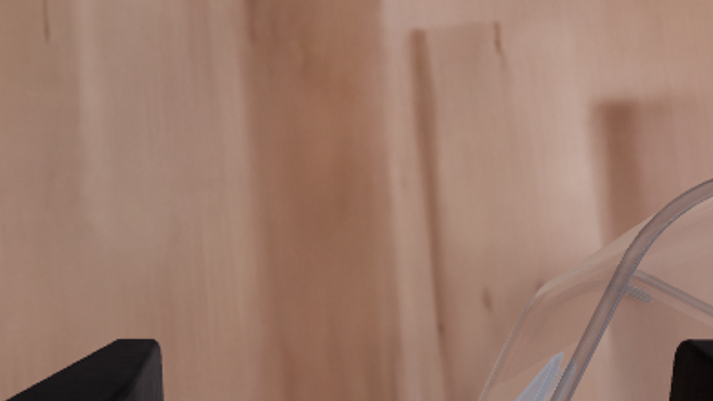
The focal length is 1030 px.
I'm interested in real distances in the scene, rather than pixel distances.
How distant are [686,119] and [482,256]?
6.6 centimetres

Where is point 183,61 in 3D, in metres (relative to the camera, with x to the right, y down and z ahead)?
(-0.046, -0.037, 0.273)

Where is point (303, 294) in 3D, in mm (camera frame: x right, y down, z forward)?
(-14, 25, 269)

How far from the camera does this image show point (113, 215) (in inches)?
10.57

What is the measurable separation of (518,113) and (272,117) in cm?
6.6

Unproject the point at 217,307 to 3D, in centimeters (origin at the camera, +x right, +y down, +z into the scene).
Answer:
(-3.6, 2.8, 26.8)

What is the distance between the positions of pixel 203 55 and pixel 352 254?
6.6 cm

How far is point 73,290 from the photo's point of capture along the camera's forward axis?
266mm

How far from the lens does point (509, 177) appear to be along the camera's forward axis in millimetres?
275

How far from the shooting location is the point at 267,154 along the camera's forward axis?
27.2cm

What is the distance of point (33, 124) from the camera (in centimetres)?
27.0

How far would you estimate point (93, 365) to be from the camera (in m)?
0.088

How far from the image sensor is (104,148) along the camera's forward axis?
27.0 centimetres

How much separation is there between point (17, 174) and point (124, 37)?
0.046 meters

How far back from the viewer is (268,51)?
275 millimetres

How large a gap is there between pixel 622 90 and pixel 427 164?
0.056m

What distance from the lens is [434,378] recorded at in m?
0.269
